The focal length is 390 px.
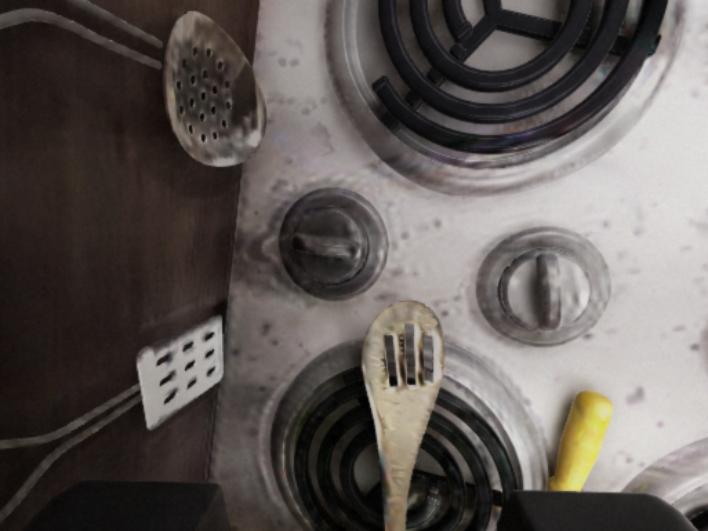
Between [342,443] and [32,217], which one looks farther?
[342,443]

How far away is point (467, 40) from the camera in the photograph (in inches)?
6.05

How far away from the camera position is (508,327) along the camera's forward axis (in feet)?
0.553

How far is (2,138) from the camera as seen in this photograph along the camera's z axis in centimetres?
9.1

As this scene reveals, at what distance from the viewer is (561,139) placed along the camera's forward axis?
15.5 centimetres

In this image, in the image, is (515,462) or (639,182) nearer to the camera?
(639,182)

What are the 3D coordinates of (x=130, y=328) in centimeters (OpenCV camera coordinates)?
(-8.0, 2.3, 14.1)

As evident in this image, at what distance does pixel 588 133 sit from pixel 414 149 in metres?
0.065

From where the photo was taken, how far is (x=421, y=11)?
149 mm

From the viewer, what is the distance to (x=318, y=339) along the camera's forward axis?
0.197m

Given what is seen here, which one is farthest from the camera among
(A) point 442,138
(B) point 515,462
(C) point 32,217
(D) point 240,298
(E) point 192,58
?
(D) point 240,298

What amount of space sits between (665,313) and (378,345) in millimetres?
120

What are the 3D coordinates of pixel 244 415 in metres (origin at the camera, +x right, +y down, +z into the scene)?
(-0.059, 0.082, 0.213)

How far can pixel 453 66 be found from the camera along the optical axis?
0.488ft

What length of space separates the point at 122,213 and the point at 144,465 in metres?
0.108

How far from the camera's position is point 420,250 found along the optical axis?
0.179m

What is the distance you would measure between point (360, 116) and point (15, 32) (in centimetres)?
11.0
